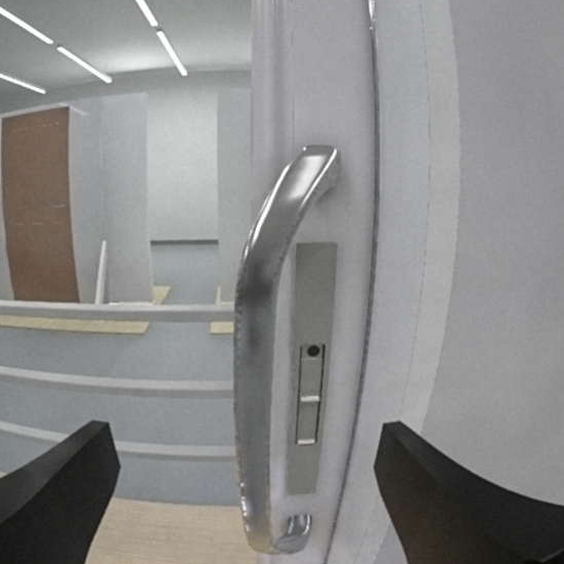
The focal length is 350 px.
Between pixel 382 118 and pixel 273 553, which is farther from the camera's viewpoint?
pixel 273 553

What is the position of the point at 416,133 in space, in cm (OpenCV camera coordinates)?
(8.8, -9.4, 20.3)

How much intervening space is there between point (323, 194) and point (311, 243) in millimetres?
31

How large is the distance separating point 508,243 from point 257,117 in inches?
8.13

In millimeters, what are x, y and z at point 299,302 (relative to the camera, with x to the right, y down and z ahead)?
(11, 13, 230)

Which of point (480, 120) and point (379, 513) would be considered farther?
point (379, 513)

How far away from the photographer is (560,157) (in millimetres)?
218

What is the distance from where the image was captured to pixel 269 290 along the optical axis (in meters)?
0.165

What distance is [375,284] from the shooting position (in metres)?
0.229

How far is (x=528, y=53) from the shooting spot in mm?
192

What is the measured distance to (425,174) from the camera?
21.1cm

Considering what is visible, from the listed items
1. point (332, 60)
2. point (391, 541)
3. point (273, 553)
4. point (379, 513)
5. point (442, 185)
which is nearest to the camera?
point (332, 60)

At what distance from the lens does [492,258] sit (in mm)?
235

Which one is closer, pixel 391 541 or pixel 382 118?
pixel 382 118

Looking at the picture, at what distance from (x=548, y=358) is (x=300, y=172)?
30.4 centimetres

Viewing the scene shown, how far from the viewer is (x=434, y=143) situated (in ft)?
0.676

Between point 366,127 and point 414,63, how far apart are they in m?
0.057

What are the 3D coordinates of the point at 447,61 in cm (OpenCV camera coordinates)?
(11.7, -14.7, 19.0)

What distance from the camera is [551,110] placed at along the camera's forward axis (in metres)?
0.206

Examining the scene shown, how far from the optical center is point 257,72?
189 millimetres

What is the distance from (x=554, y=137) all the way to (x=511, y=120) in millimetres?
53

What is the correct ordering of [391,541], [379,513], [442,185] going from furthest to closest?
[391,541], [379,513], [442,185]

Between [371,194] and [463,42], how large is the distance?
0.453ft
